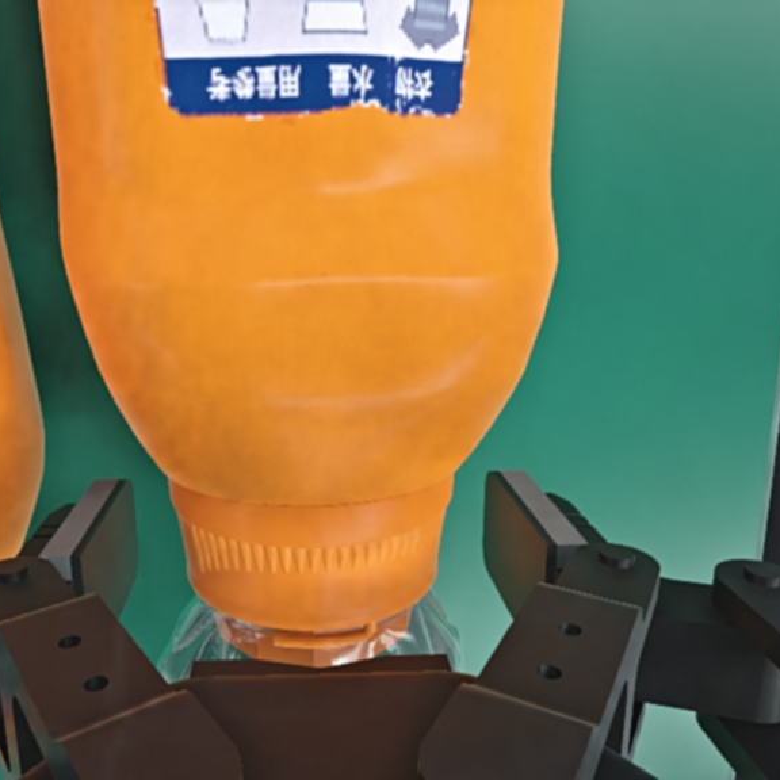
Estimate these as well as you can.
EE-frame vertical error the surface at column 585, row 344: up 0.030 m
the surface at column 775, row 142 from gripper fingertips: 0.135 m
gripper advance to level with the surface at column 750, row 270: 0.031 m
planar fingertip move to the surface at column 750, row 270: right 0.106 m, up 0.048 m
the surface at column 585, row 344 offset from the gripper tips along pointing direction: 0.031 m
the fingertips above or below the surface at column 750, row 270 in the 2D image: below
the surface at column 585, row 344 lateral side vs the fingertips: right
